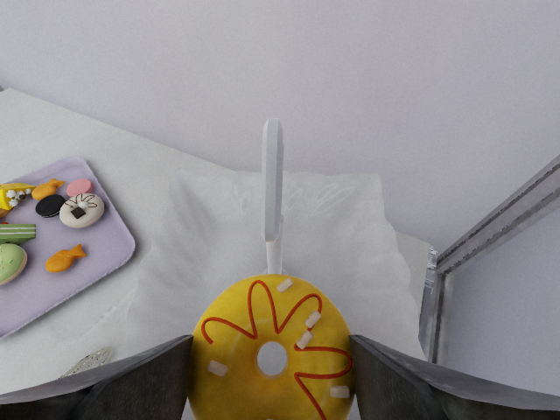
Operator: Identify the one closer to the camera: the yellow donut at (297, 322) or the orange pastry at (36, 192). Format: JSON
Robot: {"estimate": "yellow donut"}
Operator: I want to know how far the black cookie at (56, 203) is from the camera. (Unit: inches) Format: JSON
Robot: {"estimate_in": 18.8}
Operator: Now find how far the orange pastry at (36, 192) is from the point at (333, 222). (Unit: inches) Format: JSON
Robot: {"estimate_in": 22.5}
